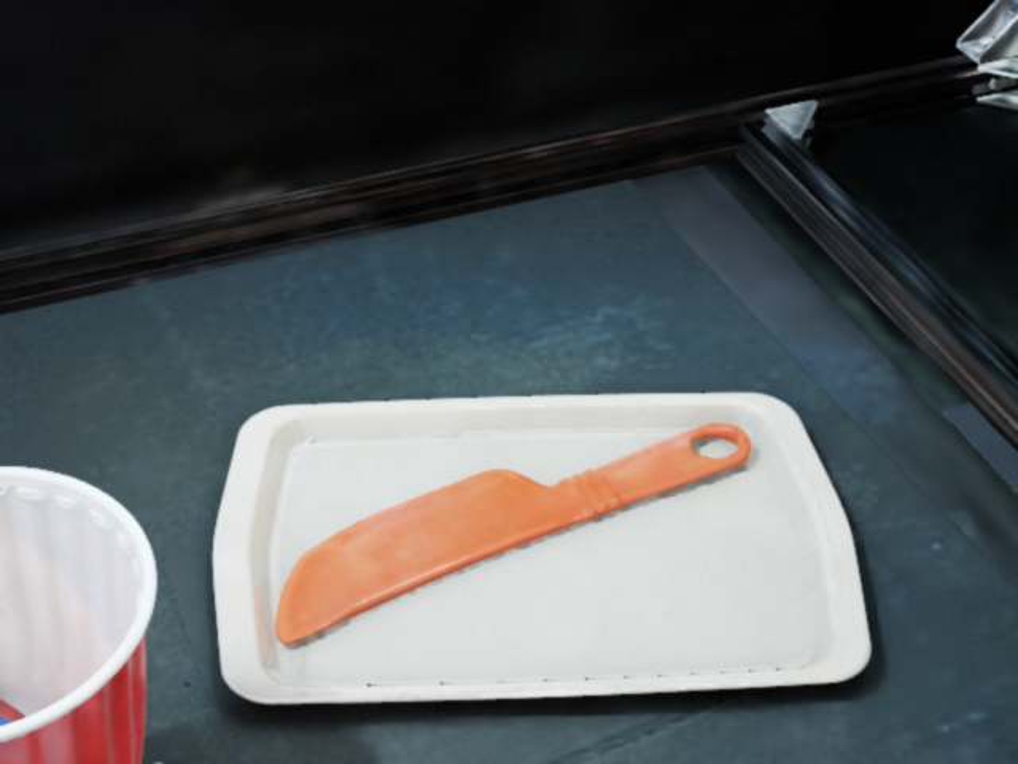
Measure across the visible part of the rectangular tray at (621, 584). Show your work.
Real size ≈ 22.9 cm
Edge pixels: (213, 557), (852, 536)
Apparent size = √((852 - 213)² + (557 - 536)²) = 639 px
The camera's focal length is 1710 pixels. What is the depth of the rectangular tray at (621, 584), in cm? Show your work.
Distance from the camera = focal length · real size / apparent size = 1710 · 22.9 / 639 = 61.3 cm
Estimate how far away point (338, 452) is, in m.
0.658
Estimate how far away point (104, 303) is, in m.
0.730
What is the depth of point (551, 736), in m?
0.558
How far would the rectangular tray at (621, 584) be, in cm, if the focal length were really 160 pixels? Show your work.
Distance from the camera = focal length · real size / apparent size = 160 · 22.9 / 639 = 5.7 cm
